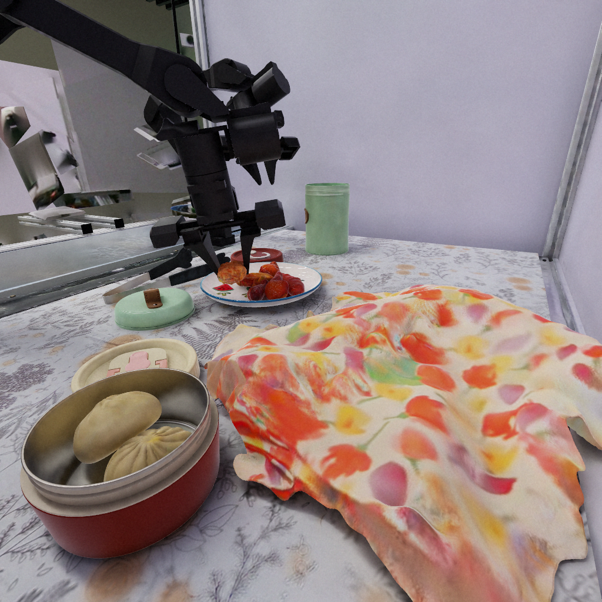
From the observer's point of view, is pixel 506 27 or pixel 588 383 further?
pixel 506 27

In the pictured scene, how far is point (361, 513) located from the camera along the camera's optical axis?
0.613 feet

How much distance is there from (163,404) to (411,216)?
86.6 cm

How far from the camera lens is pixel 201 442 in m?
0.219

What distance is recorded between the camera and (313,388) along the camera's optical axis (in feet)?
0.939

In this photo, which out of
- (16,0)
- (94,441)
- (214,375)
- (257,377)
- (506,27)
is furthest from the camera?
(506,27)

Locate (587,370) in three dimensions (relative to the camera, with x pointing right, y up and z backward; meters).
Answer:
(0.241, -0.059, -0.286)

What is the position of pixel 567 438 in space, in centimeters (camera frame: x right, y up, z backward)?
(19.5, -10.0, -24.9)

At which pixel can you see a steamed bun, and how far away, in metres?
(108, 435), 0.223 metres

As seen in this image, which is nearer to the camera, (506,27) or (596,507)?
(596,507)

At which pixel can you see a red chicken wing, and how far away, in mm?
(277, 290), 512 mm

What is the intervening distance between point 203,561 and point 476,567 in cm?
14.6

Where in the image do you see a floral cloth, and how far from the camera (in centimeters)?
(410, 373), 32.3 centimeters

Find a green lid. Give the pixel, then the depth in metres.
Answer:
(163, 314), 0.468 metres

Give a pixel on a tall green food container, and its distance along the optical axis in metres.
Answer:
[334,201], 0.762 metres

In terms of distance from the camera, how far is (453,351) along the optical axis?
346mm

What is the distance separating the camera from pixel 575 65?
2.292 ft

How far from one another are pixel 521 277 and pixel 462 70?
519 millimetres

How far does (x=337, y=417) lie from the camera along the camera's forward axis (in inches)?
10.56

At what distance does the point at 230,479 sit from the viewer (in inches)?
9.62

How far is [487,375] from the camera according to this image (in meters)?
0.319

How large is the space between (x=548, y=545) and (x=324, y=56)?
1.107m
